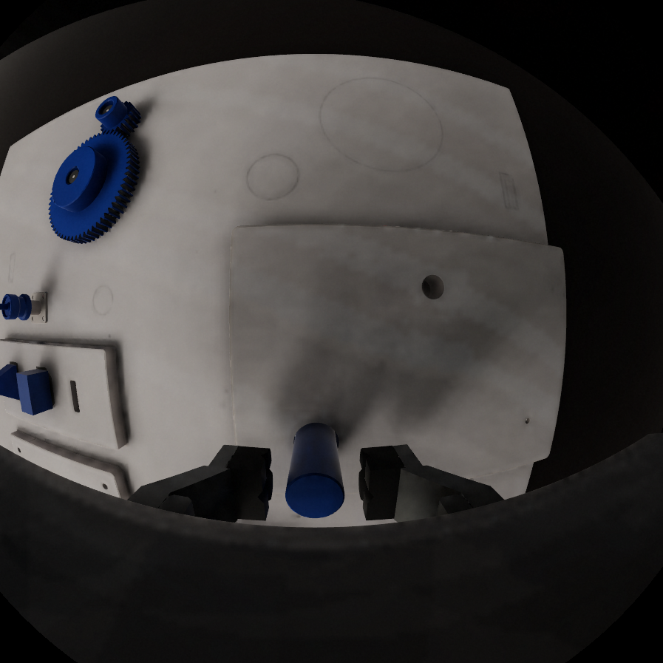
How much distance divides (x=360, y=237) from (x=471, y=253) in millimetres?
45

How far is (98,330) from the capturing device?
110 millimetres

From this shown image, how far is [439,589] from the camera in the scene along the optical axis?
2.2 cm

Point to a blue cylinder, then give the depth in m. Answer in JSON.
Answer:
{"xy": [315, 484], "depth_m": 0.068}

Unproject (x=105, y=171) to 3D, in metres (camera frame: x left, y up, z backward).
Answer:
(0.109, 0.076, -0.094)

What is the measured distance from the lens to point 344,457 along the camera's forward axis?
105 mm

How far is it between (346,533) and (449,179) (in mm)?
138

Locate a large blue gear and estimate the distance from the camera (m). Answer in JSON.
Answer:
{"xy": [106, 181], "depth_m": 0.096}

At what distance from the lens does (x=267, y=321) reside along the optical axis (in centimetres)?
10.1

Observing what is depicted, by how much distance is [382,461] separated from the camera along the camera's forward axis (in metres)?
0.07

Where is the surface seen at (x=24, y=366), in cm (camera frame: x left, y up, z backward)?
(17.7, -2.3, -10.0)

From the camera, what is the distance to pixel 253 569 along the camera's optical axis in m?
0.03

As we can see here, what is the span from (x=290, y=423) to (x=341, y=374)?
2.6 cm

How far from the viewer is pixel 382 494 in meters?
0.07

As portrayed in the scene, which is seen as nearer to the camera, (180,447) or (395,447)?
(395,447)

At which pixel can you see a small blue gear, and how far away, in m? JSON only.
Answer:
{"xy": [124, 118], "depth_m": 0.093}

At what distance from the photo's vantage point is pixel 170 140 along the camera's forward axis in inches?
4.18

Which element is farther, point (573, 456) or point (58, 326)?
point (573, 456)

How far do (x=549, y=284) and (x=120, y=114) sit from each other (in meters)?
0.23
